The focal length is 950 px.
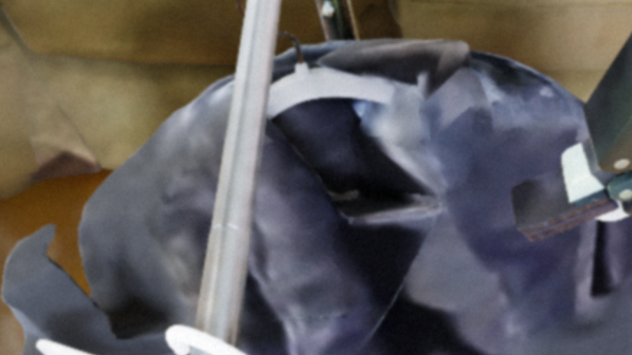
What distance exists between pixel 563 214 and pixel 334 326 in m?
0.338

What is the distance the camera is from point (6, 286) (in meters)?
0.654

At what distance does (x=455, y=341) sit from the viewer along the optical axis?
2.307 ft

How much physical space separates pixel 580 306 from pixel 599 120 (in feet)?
1.325

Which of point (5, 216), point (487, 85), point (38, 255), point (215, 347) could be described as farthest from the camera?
point (5, 216)

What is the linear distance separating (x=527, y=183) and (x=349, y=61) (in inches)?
9.15

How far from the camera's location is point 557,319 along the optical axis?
711 millimetres

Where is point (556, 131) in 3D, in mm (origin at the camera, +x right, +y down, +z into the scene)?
(150, -29, 594)

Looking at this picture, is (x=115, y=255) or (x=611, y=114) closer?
(x=611, y=114)

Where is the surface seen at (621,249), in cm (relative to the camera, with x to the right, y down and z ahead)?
(21.6, 5.1, 67.4)

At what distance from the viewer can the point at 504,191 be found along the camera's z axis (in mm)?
616

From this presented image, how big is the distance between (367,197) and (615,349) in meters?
0.237

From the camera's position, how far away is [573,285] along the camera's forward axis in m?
0.686

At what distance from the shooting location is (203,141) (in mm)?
611

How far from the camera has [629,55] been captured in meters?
0.314

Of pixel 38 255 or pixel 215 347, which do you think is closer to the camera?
pixel 215 347

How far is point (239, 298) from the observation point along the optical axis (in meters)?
0.411
